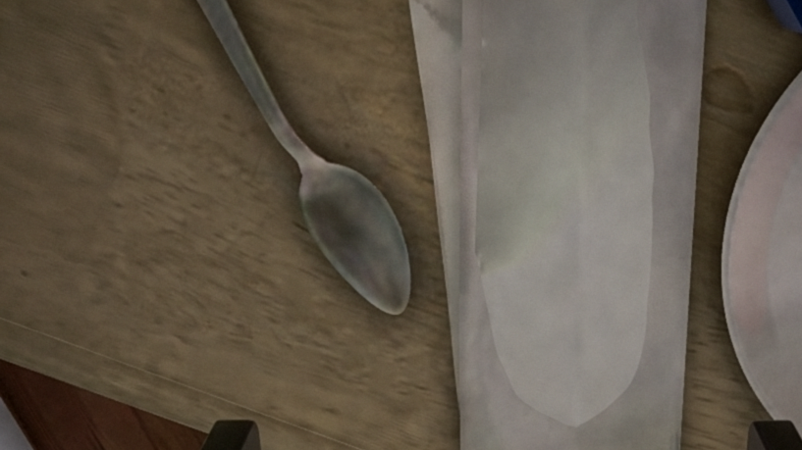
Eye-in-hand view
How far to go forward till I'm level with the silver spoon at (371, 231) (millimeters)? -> Roughly 138 millimeters ahead of the tips.
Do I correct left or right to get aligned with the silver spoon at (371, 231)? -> For the silver spoon at (371, 231), it's left.
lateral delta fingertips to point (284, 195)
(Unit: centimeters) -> 6.9 centimeters to the left.
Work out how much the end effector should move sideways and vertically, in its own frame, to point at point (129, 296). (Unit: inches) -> It's 4.8 inches to the left and 0.8 inches down in the gripper's frame.
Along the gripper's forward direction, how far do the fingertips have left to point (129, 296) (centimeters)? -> 14.0 centimeters more.
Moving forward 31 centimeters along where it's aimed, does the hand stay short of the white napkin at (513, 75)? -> no
